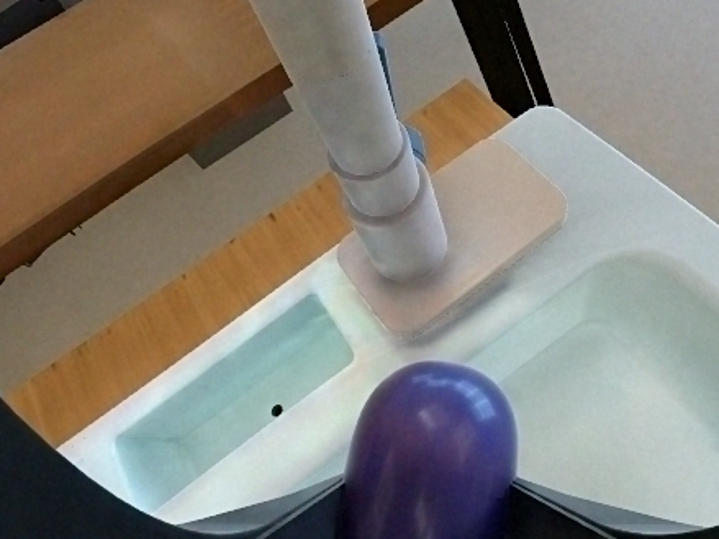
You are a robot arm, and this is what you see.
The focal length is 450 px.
### Measure how far point <277, 372> and the purple eggplant at <423, 497> are from each other. Reply in plain English.
The 3D distance between point <277, 372> and the purple eggplant at <423, 497> comes to 139mm.

### what is distance of the purple eggplant at <423, 497> to the camera
Reply in plain English.
The purple eggplant at <423, 497> lies at roughly 85mm from the camera.

### For the white faucet at <331, 10> and point <4, 240>, which is farther from the camera? Reply in plain English.
Comparing the white faucet at <331, 10> with point <4, 240>, the object at greater depth is point <4, 240>.

### How far is point <387, 487> from me, looking through this camera? Reply in plain English.
The distance between the camera and point <387, 487> comes out to 88mm.

### How far away from the viewer does point <277, 372> sit? Reply in plain English.
Point <277, 372> appears at a camera distance of 215mm.

